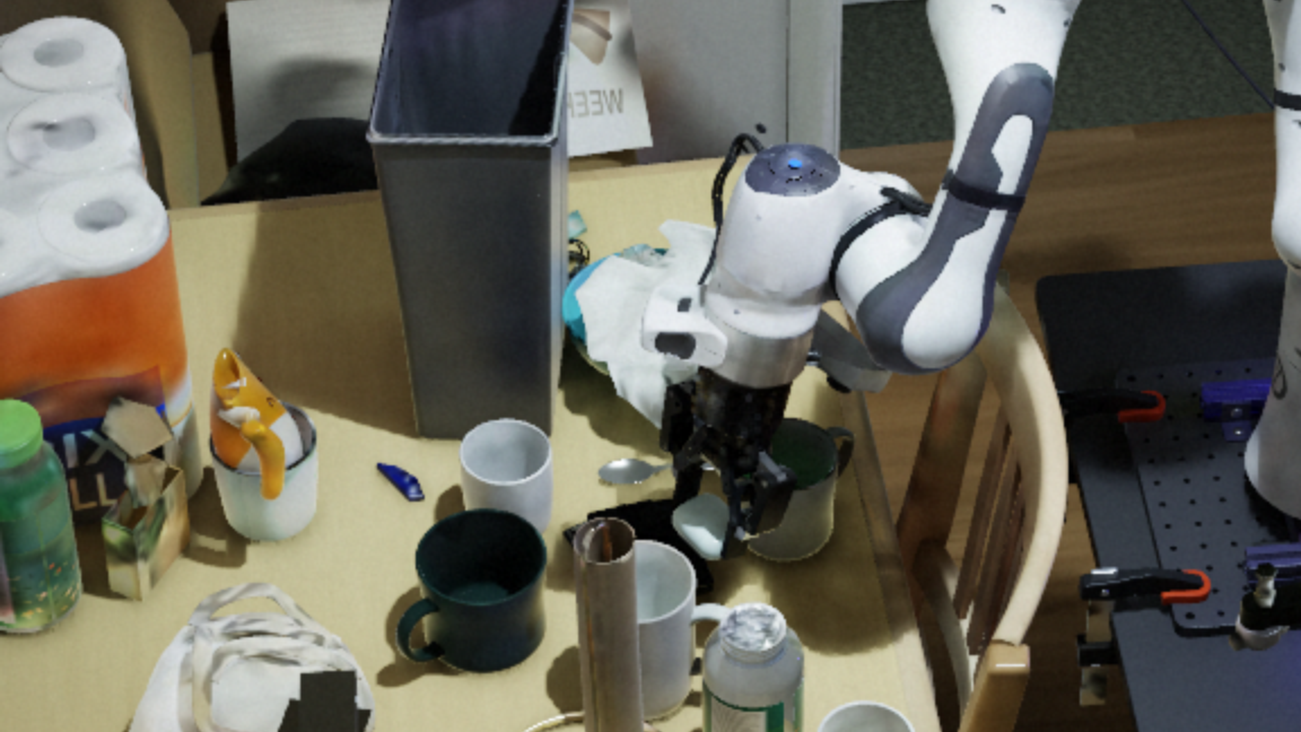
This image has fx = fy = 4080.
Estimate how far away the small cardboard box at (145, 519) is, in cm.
340.0
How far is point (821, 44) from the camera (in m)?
4.64
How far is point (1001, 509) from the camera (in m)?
3.47
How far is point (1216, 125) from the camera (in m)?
4.97
